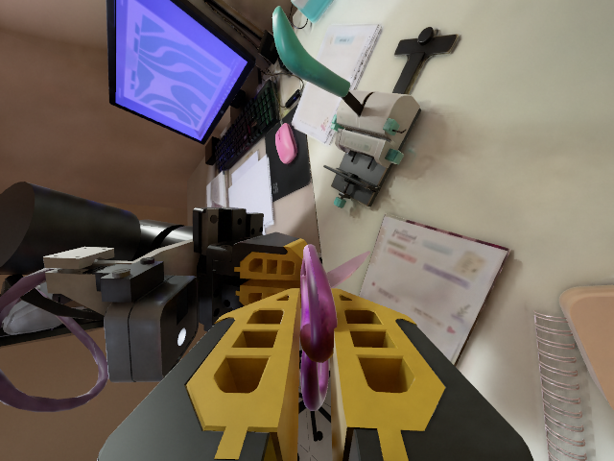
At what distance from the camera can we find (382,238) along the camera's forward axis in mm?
334

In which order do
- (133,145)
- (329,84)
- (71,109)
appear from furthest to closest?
(133,145)
(71,109)
(329,84)

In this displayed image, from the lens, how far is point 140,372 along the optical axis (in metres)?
0.092

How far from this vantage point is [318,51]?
18.43 inches

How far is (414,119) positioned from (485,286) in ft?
0.828

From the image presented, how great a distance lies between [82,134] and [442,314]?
1555mm

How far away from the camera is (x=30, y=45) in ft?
1.922

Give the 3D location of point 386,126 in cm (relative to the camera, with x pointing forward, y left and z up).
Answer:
(27.0, -10.7, 14.1)

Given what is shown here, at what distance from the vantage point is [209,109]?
26.64 inches

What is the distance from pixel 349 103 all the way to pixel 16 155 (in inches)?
71.20

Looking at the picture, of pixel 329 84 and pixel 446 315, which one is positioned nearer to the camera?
pixel 329 84

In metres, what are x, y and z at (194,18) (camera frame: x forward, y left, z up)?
(0.445, 0.251, 0.470)

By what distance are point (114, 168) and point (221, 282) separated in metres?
1.692

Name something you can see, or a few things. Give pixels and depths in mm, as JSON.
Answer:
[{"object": "pink computer mouse", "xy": [287, 145], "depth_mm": 511}, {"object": "purple scissors", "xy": [313, 369], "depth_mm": 89}]

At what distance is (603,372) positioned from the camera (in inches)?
6.32

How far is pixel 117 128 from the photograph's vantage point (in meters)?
0.944

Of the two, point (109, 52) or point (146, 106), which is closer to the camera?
point (109, 52)

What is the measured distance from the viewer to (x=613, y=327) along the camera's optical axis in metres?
0.158
